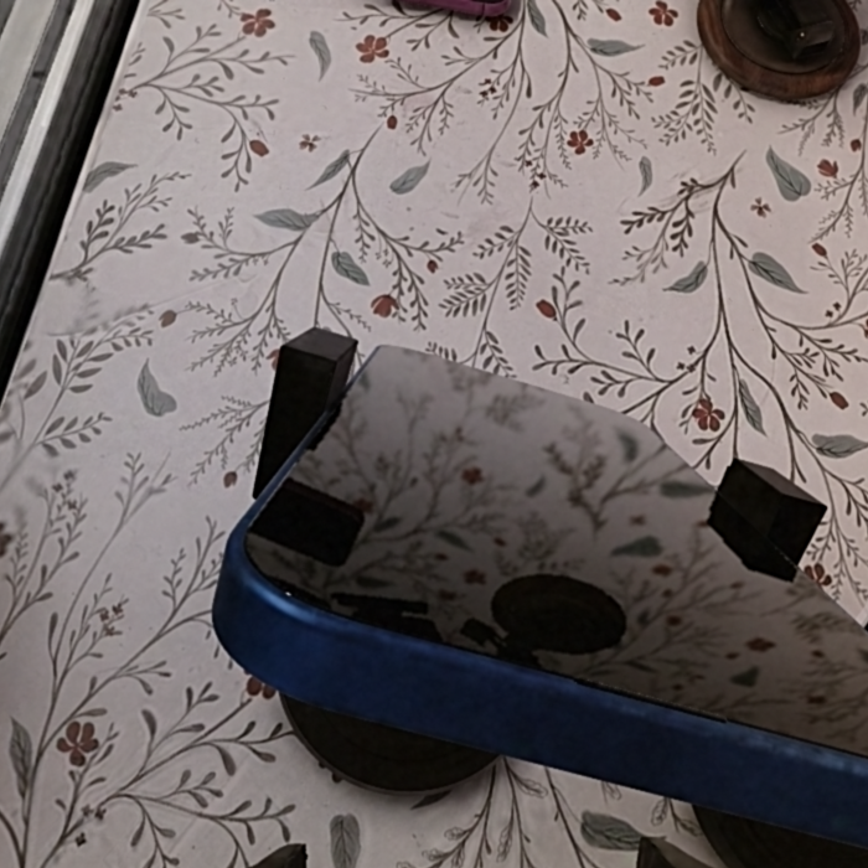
### What's the vertical misalignment between the gripper heading and pixel (205, 481), seen in the wrist cam? Use millimeters. Answer in JSON. Use signs: + is down.
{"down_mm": -61}

### What's the vertical misalignment between the gripper heading and pixel (225, 3), seen in the wrist cam? Use millimeters. Answer in JSON. Positive means down.
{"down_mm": -308}

### right shift needed to reach pixel (225, 3)? Answer in JSON.
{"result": false}

### What's the forward offset of pixel (205, 481) from the fingertips along the tool axis? Use millimeters. Answer in JSON.
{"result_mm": 180}

### Find the left/right offset of pixel (205, 481) relative to the tips of the gripper. Use millimeters. Answer in JSON. Use signs: + is right.
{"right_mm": -115}

